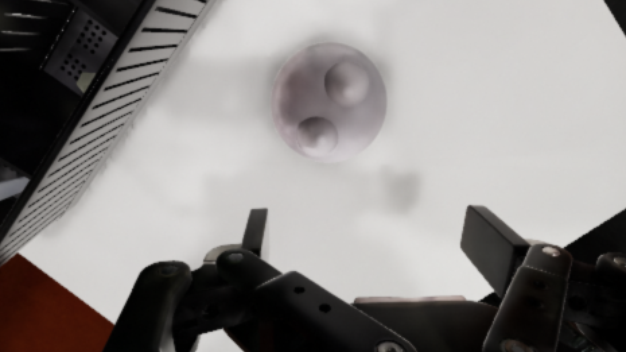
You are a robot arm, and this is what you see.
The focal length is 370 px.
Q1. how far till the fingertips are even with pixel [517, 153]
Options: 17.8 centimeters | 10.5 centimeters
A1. 10.5 centimeters

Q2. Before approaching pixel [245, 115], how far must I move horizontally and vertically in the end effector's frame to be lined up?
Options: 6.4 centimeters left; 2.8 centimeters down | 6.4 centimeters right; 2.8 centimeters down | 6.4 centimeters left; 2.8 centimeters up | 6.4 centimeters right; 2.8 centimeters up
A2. 6.4 centimeters left; 2.8 centimeters up

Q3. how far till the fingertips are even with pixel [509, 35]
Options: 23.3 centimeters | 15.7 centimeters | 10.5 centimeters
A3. 10.5 centimeters

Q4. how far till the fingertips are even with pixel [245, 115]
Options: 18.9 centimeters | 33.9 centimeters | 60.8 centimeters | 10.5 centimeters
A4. 10.5 centimeters

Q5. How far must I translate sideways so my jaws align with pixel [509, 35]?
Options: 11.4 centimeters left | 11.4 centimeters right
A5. 11.4 centimeters right

